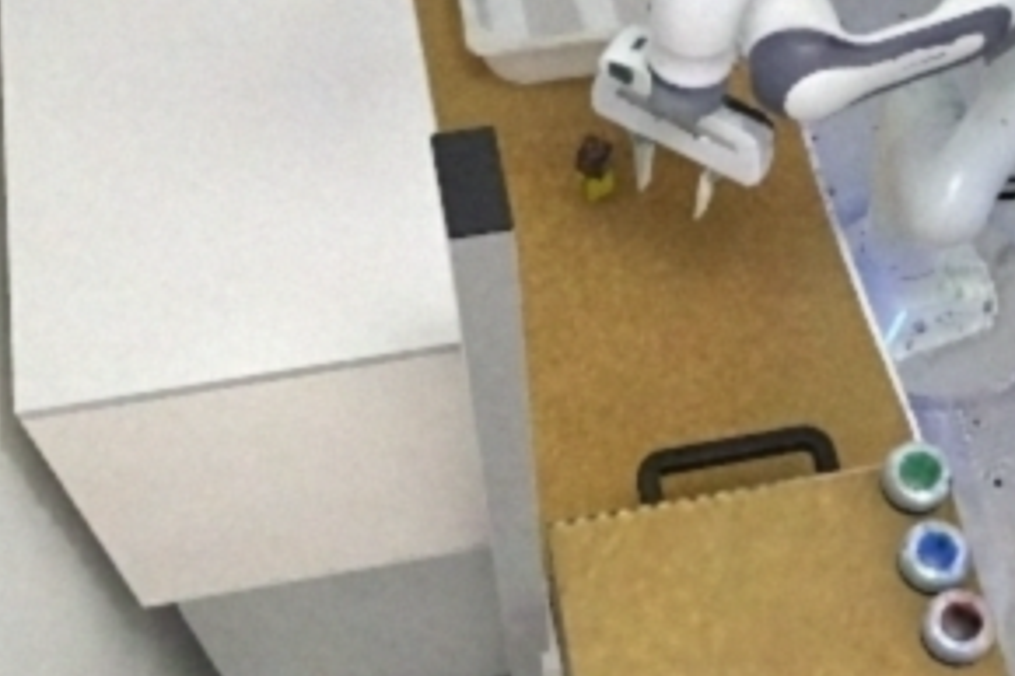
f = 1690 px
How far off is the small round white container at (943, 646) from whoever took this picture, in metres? Roughly 1.63 m.
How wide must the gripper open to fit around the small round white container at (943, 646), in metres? Roughly 0.07 m.
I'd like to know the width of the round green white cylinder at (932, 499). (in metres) Roughly 0.07 m.
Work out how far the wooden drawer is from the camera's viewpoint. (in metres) Roughly 1.82 m.
